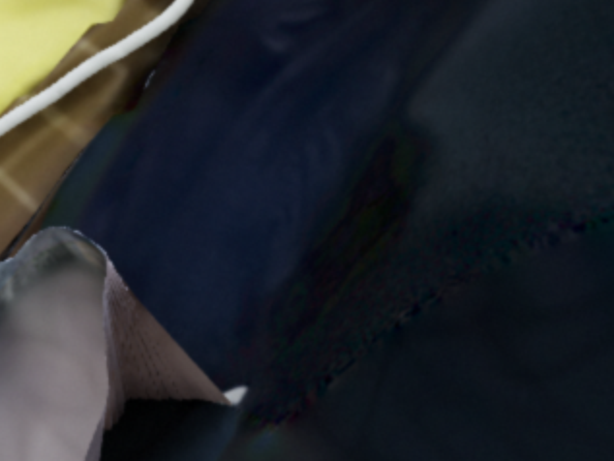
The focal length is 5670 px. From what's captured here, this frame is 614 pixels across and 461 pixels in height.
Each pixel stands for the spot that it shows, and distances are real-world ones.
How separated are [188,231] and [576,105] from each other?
18.6 cm

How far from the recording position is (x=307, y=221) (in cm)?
239.0

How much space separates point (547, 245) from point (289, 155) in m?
0.15

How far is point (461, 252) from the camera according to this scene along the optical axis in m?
2.33

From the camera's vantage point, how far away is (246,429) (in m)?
2.34

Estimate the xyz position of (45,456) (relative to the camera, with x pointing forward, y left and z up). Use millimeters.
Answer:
(2287, 106, -91)

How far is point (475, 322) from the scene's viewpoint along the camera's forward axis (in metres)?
2.31

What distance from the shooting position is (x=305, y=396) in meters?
2.33

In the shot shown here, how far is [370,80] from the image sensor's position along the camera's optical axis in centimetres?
241.4

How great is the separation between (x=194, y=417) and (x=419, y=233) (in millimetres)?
123

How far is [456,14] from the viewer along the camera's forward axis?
2.41m

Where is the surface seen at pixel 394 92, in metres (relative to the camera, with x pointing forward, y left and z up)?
(2.399, -0.037, 0.058)

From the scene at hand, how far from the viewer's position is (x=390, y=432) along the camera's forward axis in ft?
7.58

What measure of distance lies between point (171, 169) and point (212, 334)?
84 millimetres

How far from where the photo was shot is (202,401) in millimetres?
2367

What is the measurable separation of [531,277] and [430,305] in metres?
0.04

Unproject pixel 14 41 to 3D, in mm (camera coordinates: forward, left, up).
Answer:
(2471, 127, 82)
